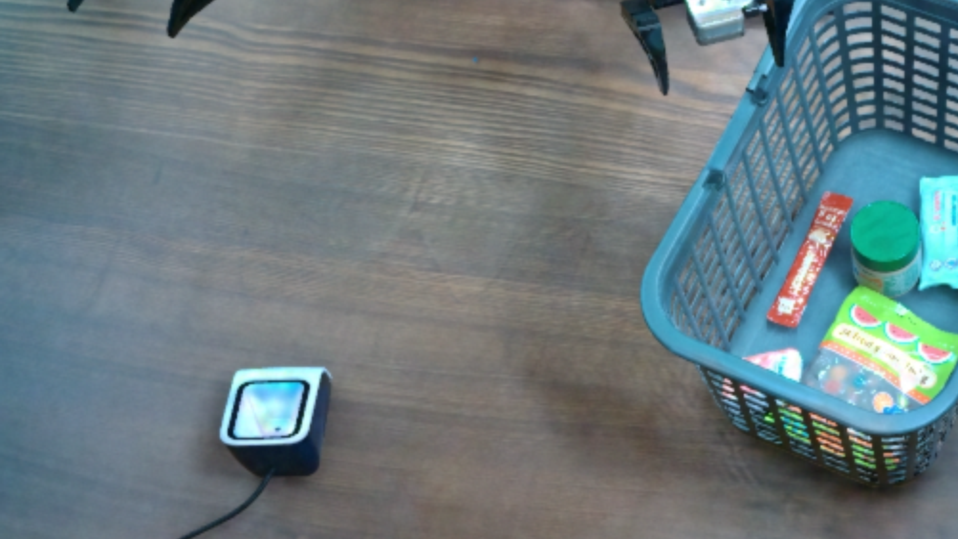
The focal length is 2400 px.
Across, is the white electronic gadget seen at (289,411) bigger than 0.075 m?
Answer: yes
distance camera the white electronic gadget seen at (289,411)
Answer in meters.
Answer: That's 2.4 m.
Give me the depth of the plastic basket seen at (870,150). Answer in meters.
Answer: About 2.4 m from the camera.
